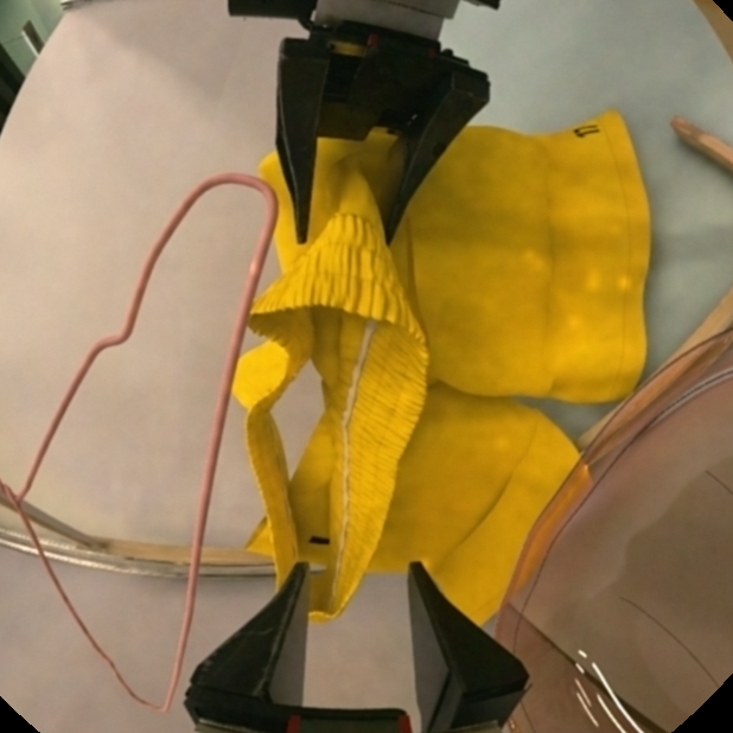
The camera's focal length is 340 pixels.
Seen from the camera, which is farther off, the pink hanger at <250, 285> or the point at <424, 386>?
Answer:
The point at <424, 386> lies farther out.
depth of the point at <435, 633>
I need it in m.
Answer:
It's 0.089 meters away.
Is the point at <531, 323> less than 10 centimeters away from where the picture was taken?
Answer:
no
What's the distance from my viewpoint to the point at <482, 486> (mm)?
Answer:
I'd say 334 millimeters.
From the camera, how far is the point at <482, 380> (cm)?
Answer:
The depth is 27.1 centimeters.
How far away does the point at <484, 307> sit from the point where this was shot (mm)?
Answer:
Around 257 millimeters.
